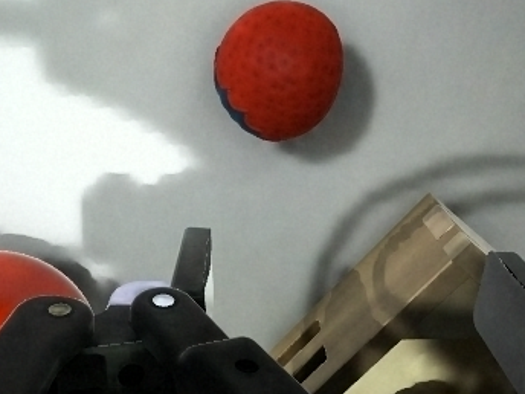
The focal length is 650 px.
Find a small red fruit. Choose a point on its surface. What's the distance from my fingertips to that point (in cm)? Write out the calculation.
Where the fingertips would meet: at (340, 258), depth ≈ 17.3 cm
Small red fruit: at (296, 40), depth ≈ 19.7 cm
Ahead = object depth - fingertip depth = 19.7 - 17.3 = 2.4 cm
Right of the fingertips ≈ -0.9 cm
Down from the fingertips ≈ -6.5 cm
Total distance = √(ahead² + right² + down²) = √(2.4² + (-0.9)² + (-6.5)²) = 7.0 cm
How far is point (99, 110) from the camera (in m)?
0.25
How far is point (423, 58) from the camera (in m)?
0.24
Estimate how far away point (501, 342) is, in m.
0.15
